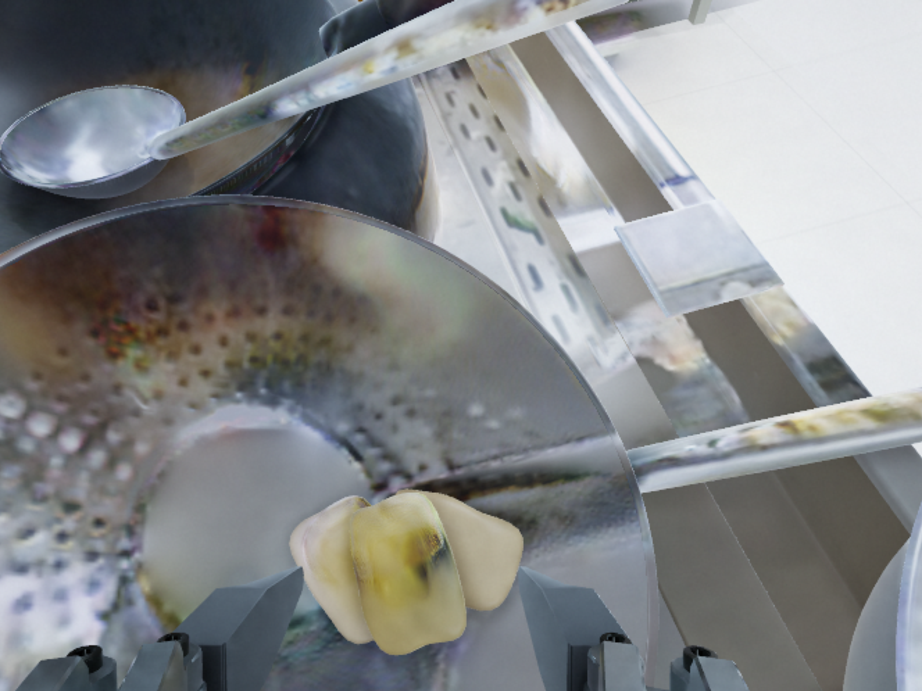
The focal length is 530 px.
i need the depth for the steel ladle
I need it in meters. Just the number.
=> 0.386
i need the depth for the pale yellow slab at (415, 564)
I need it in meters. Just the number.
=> 0.262
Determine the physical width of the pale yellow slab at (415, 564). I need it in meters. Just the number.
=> 0.051
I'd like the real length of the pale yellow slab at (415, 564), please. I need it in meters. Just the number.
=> 0.073
